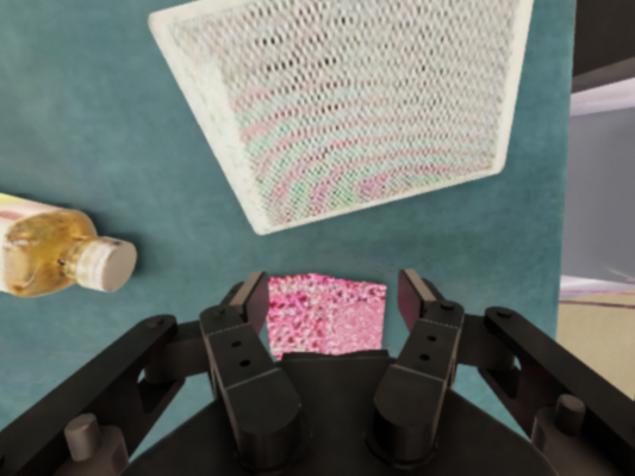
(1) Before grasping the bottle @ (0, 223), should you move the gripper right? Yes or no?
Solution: No
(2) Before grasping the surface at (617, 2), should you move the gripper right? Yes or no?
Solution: Yes
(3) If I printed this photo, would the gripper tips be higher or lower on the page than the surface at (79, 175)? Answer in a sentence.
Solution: The gripper tips are lower in the photo.
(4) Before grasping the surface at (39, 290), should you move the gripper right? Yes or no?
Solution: No
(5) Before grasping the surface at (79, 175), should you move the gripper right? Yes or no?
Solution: No
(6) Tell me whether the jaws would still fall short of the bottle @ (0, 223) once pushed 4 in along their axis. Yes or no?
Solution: No
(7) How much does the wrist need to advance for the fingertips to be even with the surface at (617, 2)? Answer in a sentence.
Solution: The forward offset of the surface at (617, 2) from the gripper's fingertips along the tool axis is 8.0 in.
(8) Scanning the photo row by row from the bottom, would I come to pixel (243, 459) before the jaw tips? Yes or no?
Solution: Yes.
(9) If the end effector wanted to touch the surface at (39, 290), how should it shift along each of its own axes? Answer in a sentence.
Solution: The hand-frame displacement from the fingertips to the surface at (39, 290) is 8.5 in to the left, 1.2 in down and 2.8 in forward.
